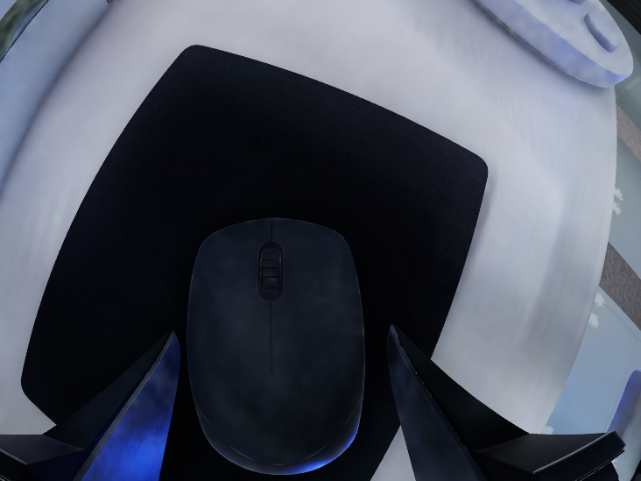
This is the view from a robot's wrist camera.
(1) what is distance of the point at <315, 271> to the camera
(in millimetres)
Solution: Maybe 103 mm.
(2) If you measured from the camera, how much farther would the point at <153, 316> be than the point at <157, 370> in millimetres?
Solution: About 35 mm.
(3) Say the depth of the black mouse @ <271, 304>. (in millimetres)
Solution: Around 95 mm.
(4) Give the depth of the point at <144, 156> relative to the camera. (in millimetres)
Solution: Close to 130 mm.
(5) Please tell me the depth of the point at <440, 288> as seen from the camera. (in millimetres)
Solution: The depth is 129 mm.
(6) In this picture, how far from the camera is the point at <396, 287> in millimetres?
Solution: Somewhere near 127 mm.
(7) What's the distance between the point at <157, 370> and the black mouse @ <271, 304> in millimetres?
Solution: Somewhere around 42 mm.
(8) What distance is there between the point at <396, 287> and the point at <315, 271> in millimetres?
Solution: I get 42 mm.
